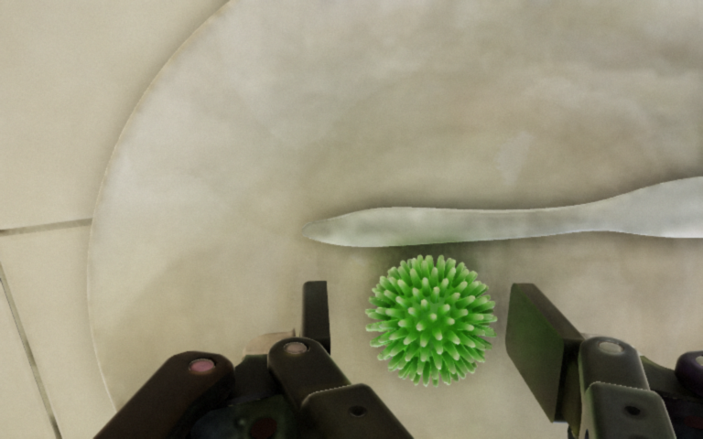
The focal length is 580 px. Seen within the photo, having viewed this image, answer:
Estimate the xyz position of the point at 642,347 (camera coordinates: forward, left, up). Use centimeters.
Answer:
(18.6, -9.3, -4.1)

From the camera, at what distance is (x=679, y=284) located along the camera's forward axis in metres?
0.178

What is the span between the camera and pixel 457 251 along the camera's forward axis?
0.595ft

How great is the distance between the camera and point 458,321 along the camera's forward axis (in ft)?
0.515

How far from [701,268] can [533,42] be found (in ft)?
0.283

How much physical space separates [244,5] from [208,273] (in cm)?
8.2

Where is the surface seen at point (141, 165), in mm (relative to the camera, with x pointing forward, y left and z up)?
(157, 57, 14)

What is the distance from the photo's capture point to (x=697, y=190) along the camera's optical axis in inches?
5.95

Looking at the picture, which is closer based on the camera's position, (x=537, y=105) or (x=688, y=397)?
(x=688, y=397)

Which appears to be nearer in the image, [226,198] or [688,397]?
[688,397]

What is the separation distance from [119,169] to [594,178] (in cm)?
13.5

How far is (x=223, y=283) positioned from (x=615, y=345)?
4.47 inches

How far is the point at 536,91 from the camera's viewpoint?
0.534 ft

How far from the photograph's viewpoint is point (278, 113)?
164mm

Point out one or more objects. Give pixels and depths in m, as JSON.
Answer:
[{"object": "green spiky ball", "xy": [416, 342], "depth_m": 0.158}, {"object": "white utensil", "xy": [674, 205], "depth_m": 0.153}]

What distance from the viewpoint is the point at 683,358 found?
0.119 meters

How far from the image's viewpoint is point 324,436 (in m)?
0.088

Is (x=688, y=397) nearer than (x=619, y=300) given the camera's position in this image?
Yes
